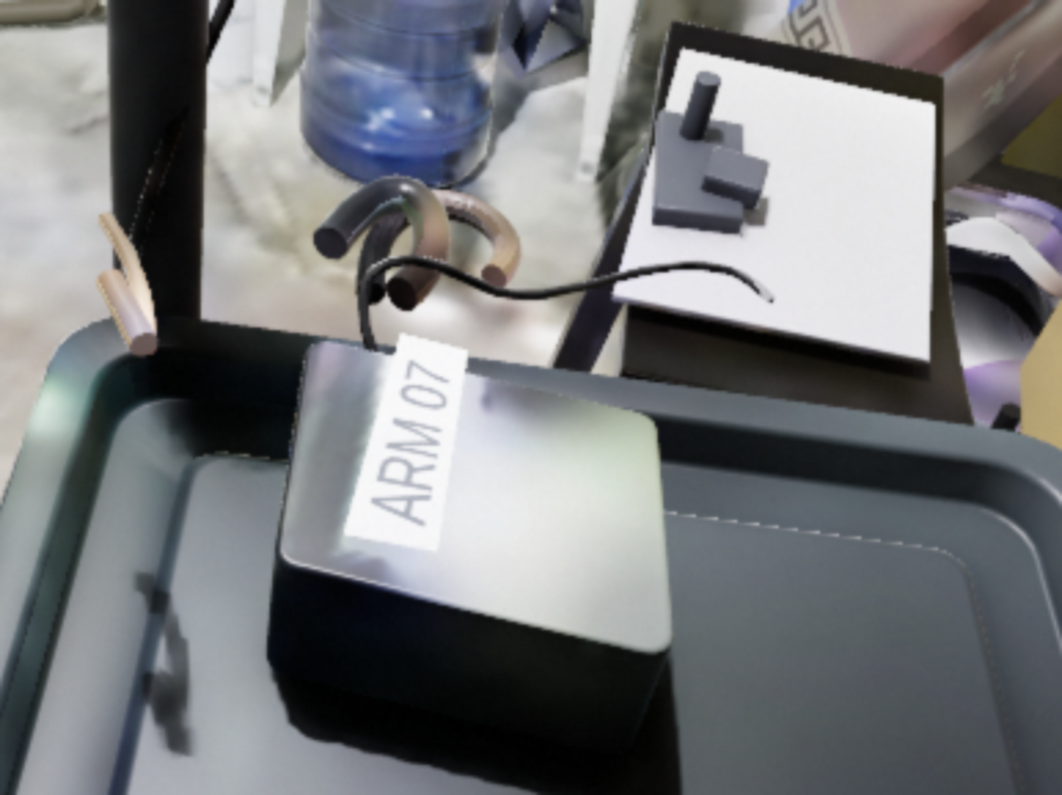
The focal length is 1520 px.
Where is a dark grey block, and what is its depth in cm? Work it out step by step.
Pixel: (708, 158)
Endpoints: (654, 150), (751, 155)
Size in the image = √((751 - 654)² + (155 - 150)²) = 97 px
Real size ≈ 6.5 cm
Depth = focal length · real size / size in the image = 1520 · 6.5 / 97 = 101.9 cm
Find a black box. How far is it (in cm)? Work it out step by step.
Pixel: (513, 510)
Endpoints: (283, 490), (668, 583)
Size in the image = √((668 - 283)² + (583 - 490)²) = 396 px
Real size ≈ 11.7 cm
Depth = focal length · real size / size in the image = 1520 · 11.7 / 396 = 44.9 cm
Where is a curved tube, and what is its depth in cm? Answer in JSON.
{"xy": [502, 270], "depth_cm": 71.7}
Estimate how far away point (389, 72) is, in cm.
204.5
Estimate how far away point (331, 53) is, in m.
2.076
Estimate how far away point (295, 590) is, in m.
0.442
